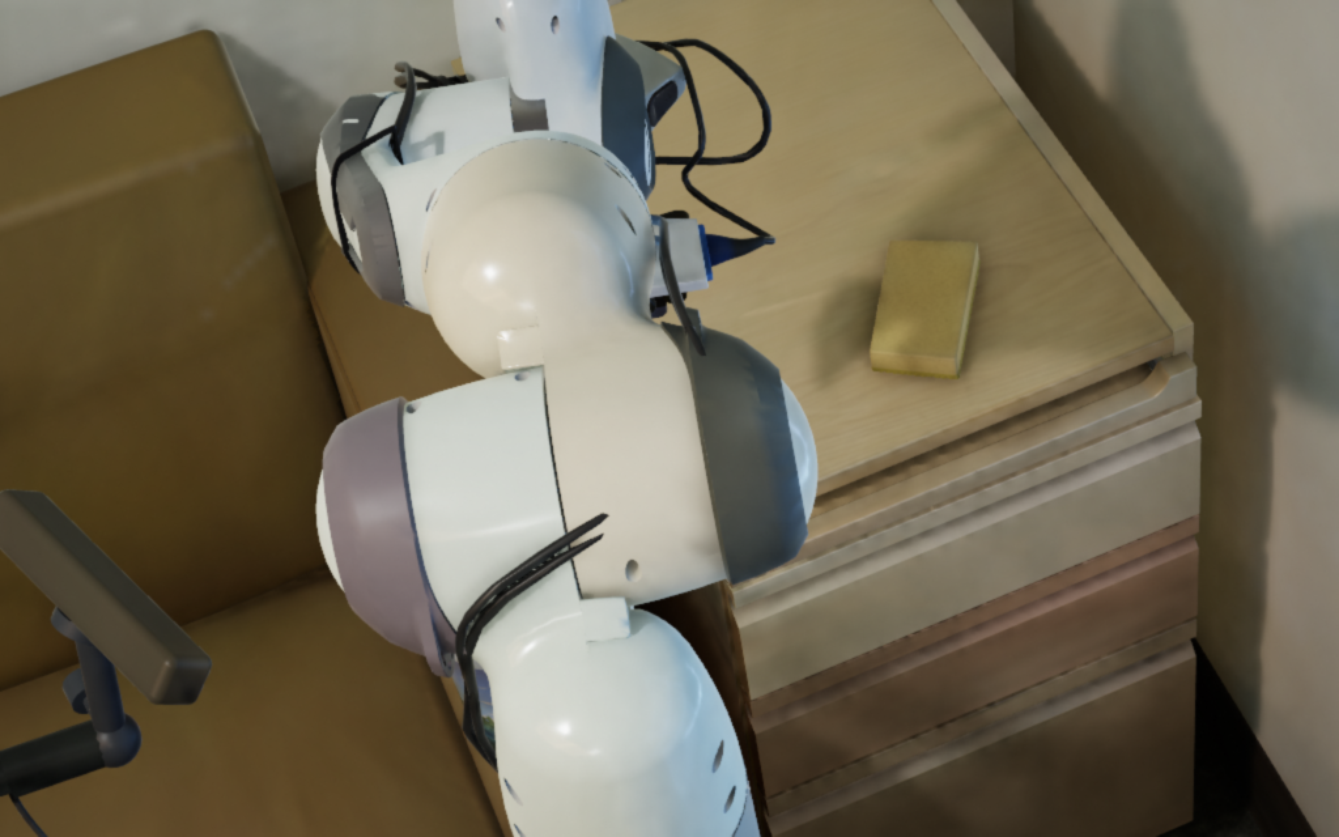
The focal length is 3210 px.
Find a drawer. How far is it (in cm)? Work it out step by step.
Location: (1146, 569)
Edge pixels: (750, 742), (1197, 574)
Apparent span = √((1197 − 750)² + (742 − 574)²) = 478 px
True span ≈ 39.2 cm
Depth = focal length × true span ÷ apparent span = 3210 × 39.2 ÷ 478 = 263.2 cm
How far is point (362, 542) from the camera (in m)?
1.368
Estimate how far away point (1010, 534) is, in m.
2.439
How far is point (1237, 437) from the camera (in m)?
2.657
